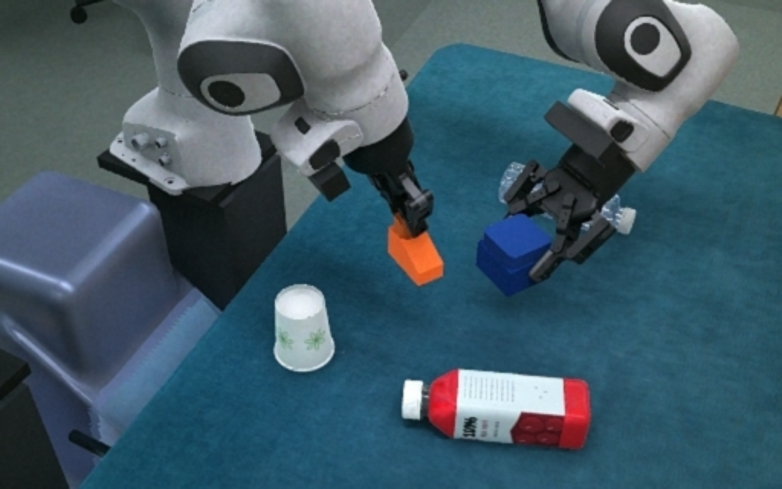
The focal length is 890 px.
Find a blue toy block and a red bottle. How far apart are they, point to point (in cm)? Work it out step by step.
Blue toy block: pixel (501, 251), depth ≈ 99.9 cm
Red bottle: pixel (483, 396), depth ≈ 92.1 cm
Gap in the image plane ≈ 15.2 cm
Depth gap = 99.9 − 92.1 = 7.8 cm
Distance = √(gap in the image plane² + depth gap²) = √(15.2² + 7.8²) = 17.1 cm
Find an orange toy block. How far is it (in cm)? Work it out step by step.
Location: (426, 268)
Opposite edges: (392, 225), (438, 278)
Span in the image = √((438 − 392)² + (278 − 225)²) = 70 px
Actual span ≈ 7.6 cm
Distance from the camera = focal length × actual span / span in the image = 890 × 7.6 / 70 = 96.6 cm
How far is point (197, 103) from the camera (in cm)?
117.2
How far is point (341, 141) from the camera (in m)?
0.803
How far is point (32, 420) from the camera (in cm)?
102.9
